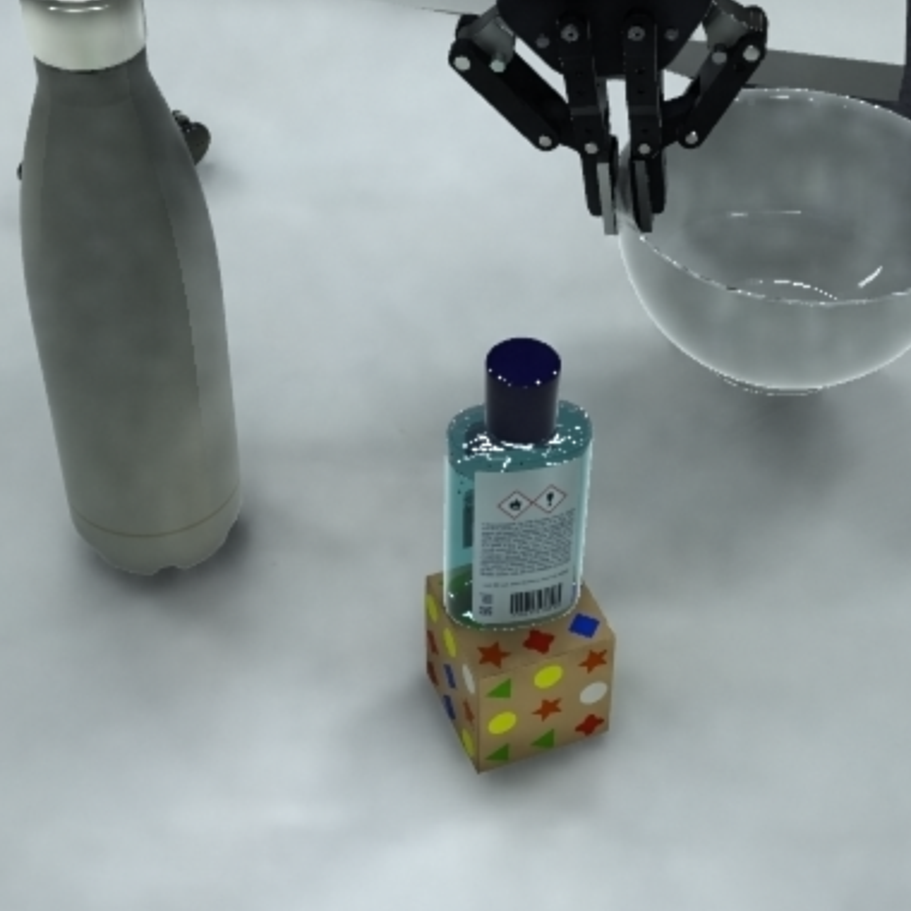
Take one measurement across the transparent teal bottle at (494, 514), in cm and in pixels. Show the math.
True size: about 4.8 cm
Endpoints: (446, 513), (584, 516)
Size in pixels = sqrt((584 - 446)^2 + (516 - 513)^2) = 138 px
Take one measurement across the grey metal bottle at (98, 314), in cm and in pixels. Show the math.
True size: about 6.8 cm
Endpoints: (31, 324), (222, 296)
Size in pixels = sqrt((222 - 31)^2 + (324 - 296)^2) = 193 px
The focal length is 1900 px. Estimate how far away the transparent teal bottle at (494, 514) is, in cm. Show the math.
Depth = focal length * true size / size in pixels = 1900 * 4.8 / 138 = 66.1 cm
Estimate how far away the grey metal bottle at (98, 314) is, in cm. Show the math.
Depth = focal length * true size / size in pixels = 1900 * 6.8 / 193 = 66.9 cm
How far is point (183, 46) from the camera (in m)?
1.043
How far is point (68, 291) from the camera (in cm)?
65.6
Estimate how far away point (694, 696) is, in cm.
72.9
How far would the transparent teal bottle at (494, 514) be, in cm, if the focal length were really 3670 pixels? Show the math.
Depth = focal length * true size / size in pixels = 3670 * 4.8 / 138 = 127.7 cm
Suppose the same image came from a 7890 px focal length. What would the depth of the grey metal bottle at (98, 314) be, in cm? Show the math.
Depth = focal length * true size / size in pixels = 7890 * 6.8 / 193 = 278.0 cm
